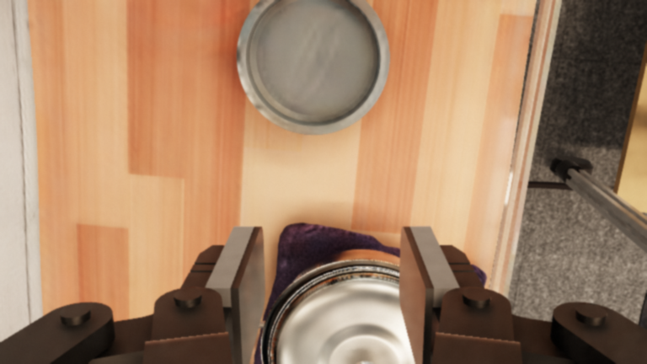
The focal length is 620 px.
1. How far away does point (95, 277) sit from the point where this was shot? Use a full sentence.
Point (95, 277) appears at a camera distance of 34.1cm.
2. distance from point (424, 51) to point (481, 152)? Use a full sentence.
A straight line from point (424, 51) to point (481, 152) would be 5.8cm long.
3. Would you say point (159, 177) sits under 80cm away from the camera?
yep
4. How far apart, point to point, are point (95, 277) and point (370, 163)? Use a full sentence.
Going straight from point (95, 277) to point (370, 163) covers 16.3cm.
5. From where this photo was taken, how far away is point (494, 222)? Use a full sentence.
From the lens, point (494, 222) is about 32.1cm away.
